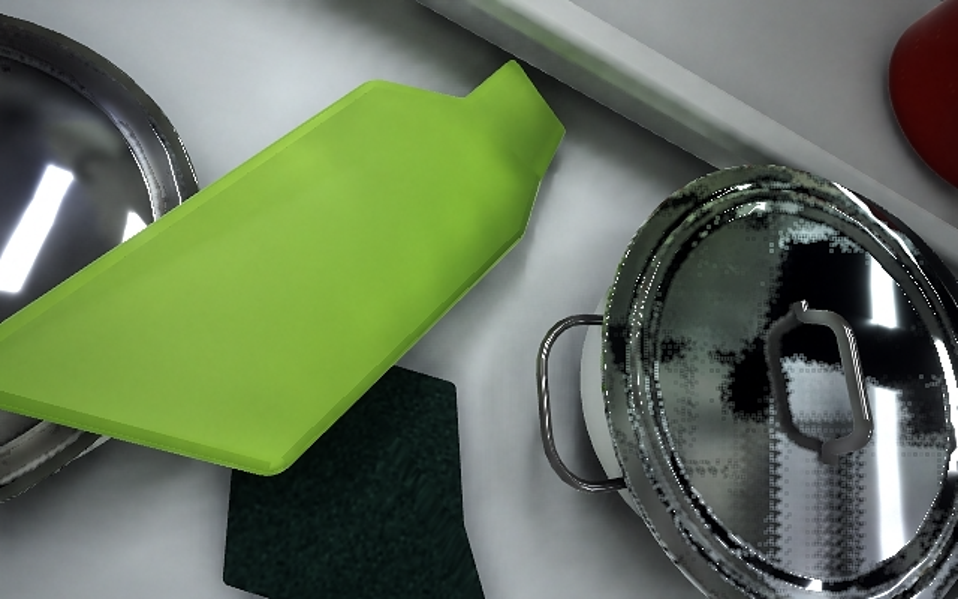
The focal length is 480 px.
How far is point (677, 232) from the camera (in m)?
0.100
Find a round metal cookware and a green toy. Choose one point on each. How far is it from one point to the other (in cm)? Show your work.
Round metal cookware: at (171, 138), depth ~ 9.9 cm
Green toy: at (377, 231), depth ~ 9.9 cm
Difference in the image plane ~ 4.7 cm
Depth difference = 9.9 - 9.9 = 0.0 cm
Straight-line distance = sqrt(difference in the image plane**2 + depth difference**2) = sqrt(4.7**2 + 0.0**2) = 4.7 cm
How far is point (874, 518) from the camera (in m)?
0.098
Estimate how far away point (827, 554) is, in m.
0.094
